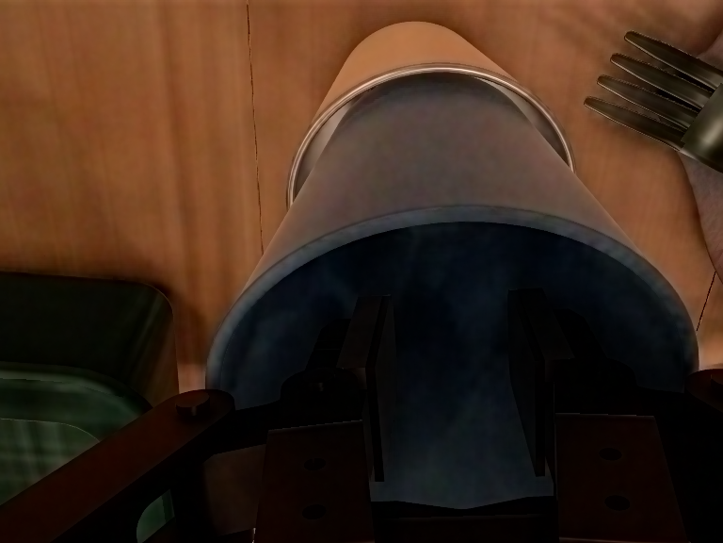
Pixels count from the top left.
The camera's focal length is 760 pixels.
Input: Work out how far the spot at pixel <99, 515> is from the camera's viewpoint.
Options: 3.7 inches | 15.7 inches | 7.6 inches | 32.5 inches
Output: 3.7 inches
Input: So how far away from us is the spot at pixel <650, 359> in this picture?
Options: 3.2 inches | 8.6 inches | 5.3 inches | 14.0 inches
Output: 5.3 inches
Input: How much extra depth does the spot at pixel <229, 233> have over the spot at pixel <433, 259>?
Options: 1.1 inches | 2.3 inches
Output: 2.3 inches
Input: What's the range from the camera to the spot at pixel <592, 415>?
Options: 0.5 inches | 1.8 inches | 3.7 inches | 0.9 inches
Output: 3.7 inches
